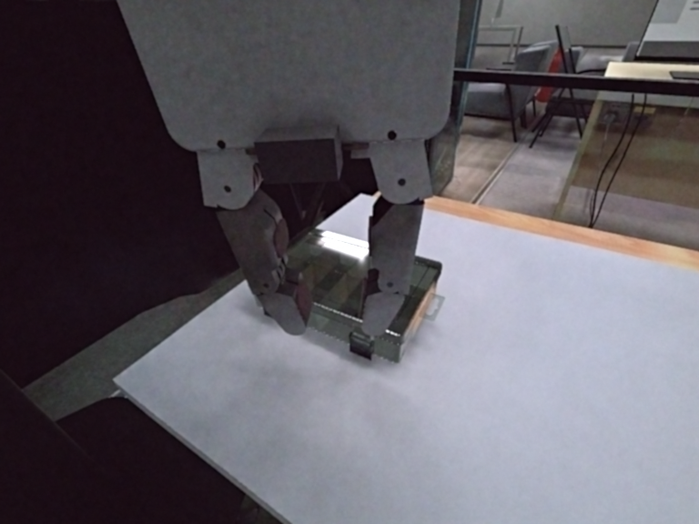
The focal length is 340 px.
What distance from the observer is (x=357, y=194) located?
178.7 cm

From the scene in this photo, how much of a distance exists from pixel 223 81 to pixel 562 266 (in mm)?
477

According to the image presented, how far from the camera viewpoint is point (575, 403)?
1.000 feet

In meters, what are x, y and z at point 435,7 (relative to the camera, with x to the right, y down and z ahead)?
(0.037, -0.110, 0.146)

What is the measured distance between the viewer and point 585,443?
276mm

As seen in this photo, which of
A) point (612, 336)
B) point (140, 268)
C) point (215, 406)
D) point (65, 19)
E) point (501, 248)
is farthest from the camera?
point (140, 268)

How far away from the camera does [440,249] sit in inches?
20.07

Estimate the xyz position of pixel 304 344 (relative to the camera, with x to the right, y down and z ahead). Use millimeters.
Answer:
(-49, 90, 369)

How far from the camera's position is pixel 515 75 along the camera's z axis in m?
1.04

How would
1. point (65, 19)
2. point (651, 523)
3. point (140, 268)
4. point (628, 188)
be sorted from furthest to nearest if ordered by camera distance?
point (628, 188) → point (140, 268) → point (65, 19) → point (651, 523)

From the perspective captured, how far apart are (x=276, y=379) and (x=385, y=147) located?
25.0cm

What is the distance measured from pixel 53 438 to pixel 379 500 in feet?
1.56

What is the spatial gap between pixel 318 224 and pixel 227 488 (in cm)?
146.5

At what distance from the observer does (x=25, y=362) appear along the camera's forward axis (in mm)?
1092

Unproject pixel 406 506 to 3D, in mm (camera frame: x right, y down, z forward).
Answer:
(41, 177, 245)

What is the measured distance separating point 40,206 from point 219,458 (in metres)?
1.03

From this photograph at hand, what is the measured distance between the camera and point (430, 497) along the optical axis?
24.9cm

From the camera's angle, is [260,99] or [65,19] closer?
[260,99]

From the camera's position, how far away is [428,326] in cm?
38.6

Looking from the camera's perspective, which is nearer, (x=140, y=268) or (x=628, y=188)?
(x=140, y=268)

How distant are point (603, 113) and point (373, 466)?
1.58m

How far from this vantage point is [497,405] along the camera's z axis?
306 mm

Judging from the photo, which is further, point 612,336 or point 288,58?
point 612,336
